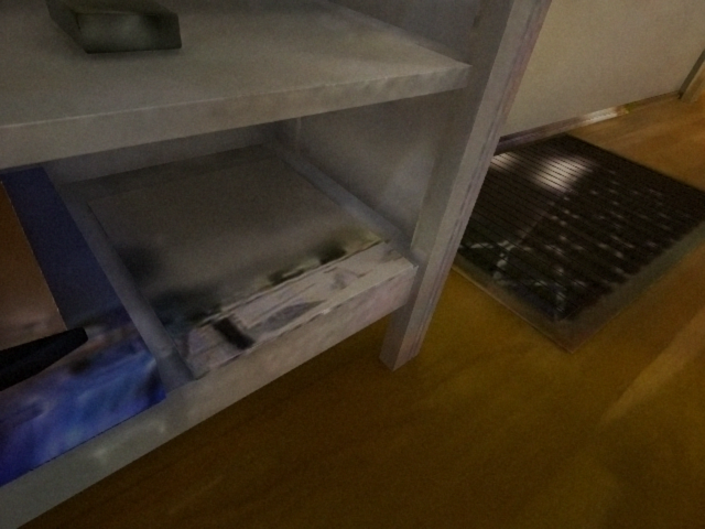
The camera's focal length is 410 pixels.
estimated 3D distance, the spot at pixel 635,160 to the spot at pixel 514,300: 86.7 cm.
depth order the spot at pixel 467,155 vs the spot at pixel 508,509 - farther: The spot at pixel 508,509.
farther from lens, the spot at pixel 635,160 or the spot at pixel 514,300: The spot at pixel 635,160.
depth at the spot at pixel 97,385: 22.7 cm.
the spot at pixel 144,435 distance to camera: 28.9 cm.
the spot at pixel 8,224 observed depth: 28.5 cm.
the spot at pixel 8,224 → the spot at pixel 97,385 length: 14.7 cm.
